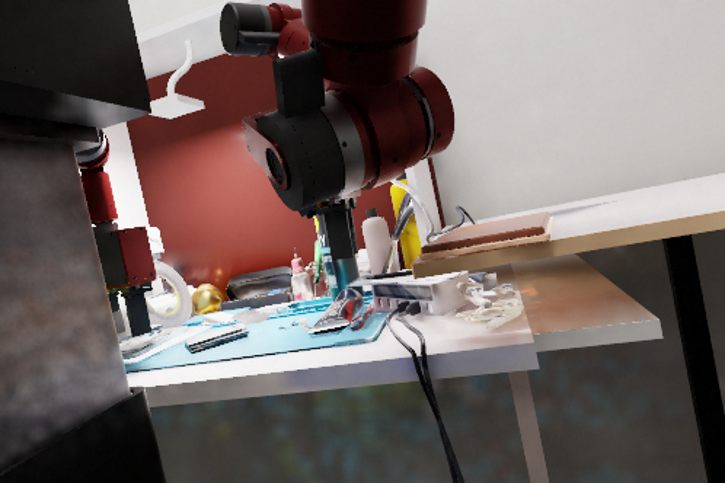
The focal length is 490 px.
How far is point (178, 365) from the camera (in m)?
0.637
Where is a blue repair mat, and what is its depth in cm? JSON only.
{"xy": [173, 357], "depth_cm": 69.7}
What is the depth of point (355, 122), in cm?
35.7
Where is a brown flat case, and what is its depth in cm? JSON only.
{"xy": [520, 234], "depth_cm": 45.2}
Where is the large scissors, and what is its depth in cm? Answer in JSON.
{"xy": [401, 223], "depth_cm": 81.6}
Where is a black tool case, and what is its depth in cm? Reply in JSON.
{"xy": [236, 285], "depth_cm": 100.7}
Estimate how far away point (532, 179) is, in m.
0.924
